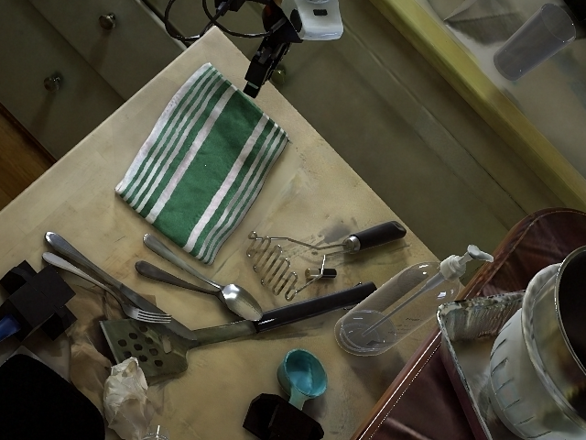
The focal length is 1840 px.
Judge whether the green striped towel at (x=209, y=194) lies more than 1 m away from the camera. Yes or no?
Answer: yes
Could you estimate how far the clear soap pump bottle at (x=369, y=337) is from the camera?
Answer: 2.58 m
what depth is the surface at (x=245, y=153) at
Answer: 2.69 m
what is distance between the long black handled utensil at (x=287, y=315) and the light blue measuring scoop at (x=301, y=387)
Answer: 0.10 m
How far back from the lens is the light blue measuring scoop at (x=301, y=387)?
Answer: 2.54 m
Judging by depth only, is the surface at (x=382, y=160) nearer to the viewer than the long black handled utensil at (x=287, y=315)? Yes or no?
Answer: no
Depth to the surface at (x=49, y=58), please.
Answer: 3.53 m
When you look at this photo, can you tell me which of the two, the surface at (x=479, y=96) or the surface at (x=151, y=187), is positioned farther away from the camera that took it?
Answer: the surface at (x=479, y=96)
